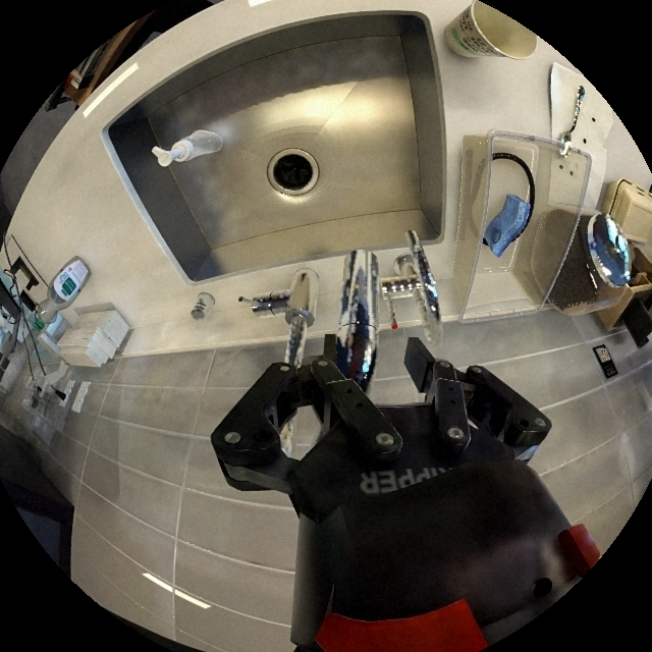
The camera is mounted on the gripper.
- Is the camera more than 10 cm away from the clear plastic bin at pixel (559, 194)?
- Yes
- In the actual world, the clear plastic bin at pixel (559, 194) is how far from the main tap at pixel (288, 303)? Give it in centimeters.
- Approx. 51.3 cm
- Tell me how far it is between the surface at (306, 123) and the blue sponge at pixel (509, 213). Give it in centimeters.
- Approx. 41.7 cm
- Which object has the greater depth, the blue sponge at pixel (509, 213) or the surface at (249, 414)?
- The blue sponge at pixel (509, 213)
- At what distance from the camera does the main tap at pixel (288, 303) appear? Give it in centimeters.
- Approx. 42.5 cm
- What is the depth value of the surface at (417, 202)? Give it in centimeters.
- Approx. 50.5 cm
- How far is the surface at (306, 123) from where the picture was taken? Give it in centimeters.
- Approx. 38.3 cm
